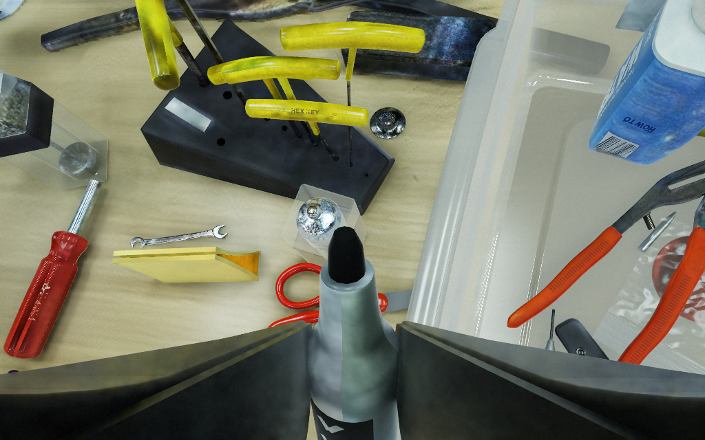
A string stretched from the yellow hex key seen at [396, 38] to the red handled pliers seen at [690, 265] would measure 0.248 metres.
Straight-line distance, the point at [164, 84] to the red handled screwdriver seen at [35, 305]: 0.227 metres.
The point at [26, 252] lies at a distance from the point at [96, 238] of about 0.068 metres.
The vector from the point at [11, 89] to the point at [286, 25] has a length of 0.240 metres.
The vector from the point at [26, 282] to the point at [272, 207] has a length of 0.230 metres.
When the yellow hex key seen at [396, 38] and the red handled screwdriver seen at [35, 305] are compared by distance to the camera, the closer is the yellow hex key.
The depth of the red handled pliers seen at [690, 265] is 0.305 metres.
